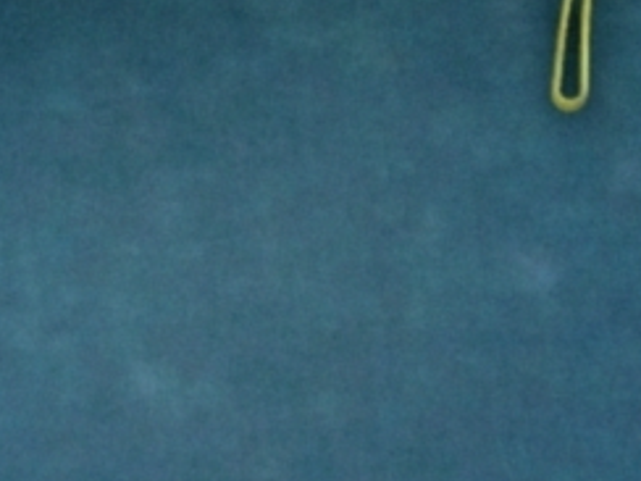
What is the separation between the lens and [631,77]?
1.001 ft

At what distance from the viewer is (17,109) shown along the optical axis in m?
0.290

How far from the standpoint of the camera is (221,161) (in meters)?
0.289

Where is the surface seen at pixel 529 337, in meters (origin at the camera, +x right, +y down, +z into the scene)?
(0.052, 0.025, 0.278)

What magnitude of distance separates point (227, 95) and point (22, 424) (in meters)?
0.102

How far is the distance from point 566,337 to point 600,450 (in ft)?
0.095

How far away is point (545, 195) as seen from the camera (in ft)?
0.957

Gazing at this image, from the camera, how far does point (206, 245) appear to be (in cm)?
28.1

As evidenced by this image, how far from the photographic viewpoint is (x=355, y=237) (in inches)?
11.19

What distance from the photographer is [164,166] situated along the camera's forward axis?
287 millimetres

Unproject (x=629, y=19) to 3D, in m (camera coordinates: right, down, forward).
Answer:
(0.083, -0.059, 0.311)

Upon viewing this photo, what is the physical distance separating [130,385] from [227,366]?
0.024 metres

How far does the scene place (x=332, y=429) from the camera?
0.875 feet

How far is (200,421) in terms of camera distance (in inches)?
10.44

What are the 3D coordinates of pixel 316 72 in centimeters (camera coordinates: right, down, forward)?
(-0.1, -4.5, 30.0)
